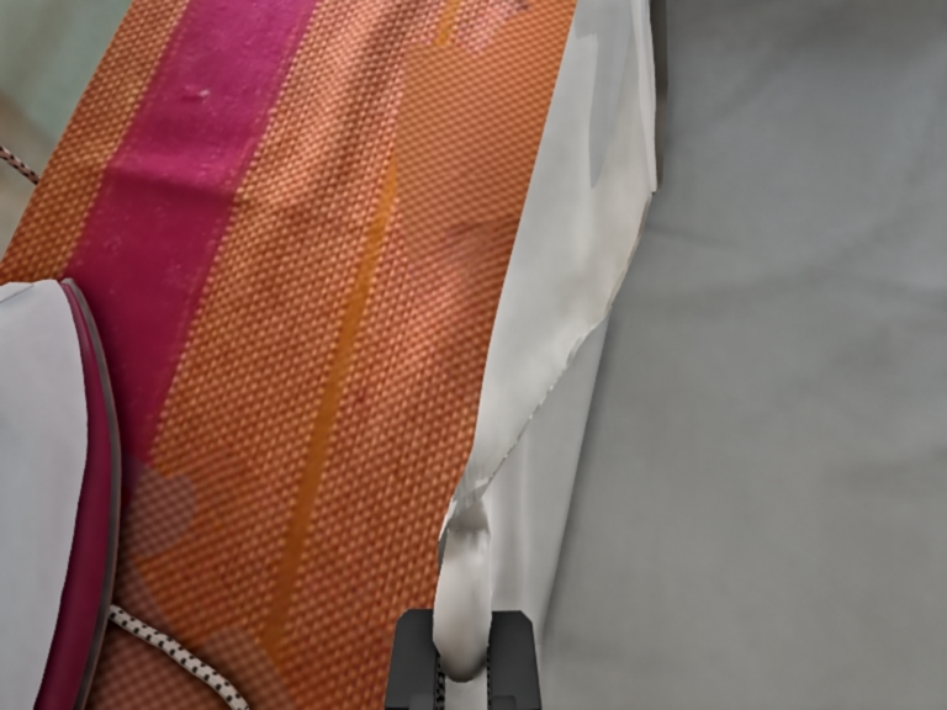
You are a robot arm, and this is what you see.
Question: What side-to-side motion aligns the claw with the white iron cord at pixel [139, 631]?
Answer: Left: 15.6 centimeters.

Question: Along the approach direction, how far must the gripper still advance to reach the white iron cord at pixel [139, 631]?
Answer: About 8.1 centimeters.

